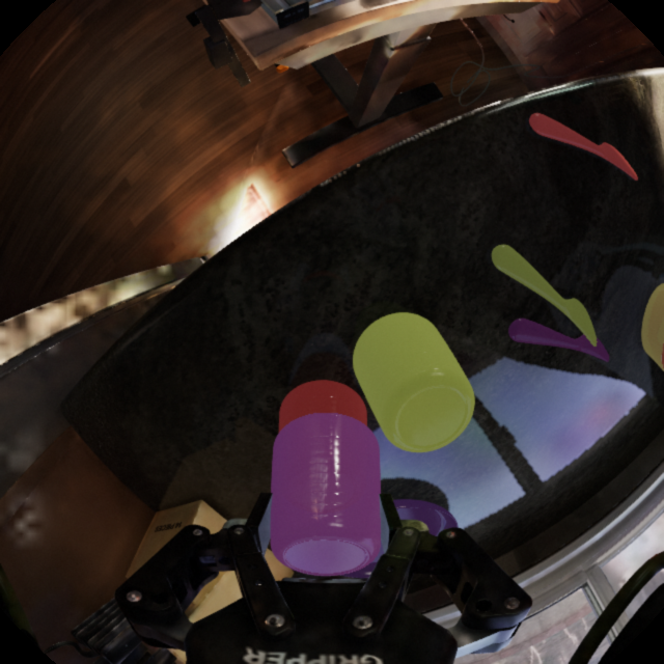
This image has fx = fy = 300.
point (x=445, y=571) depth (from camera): 9.6 cm.
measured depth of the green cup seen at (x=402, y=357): 16.8 cm.
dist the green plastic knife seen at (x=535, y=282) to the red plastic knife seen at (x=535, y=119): 14.3 cm.
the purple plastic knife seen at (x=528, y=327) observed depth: 22.0 cm.
